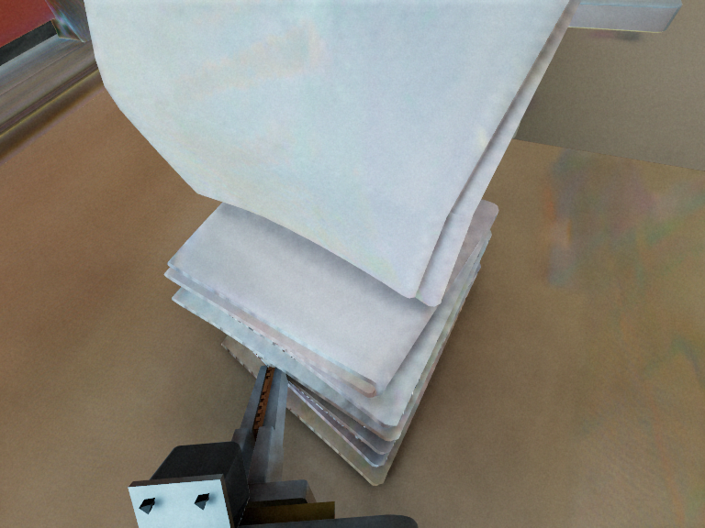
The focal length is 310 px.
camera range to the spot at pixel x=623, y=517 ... 171 millimetres
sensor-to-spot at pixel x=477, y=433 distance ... 199 millimetres
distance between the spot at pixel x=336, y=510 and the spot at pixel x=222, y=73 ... 227 millimetres
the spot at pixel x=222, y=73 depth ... 105 millimetres
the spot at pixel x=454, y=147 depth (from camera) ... 78 millimetres
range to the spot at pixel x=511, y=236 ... 274 millimetres
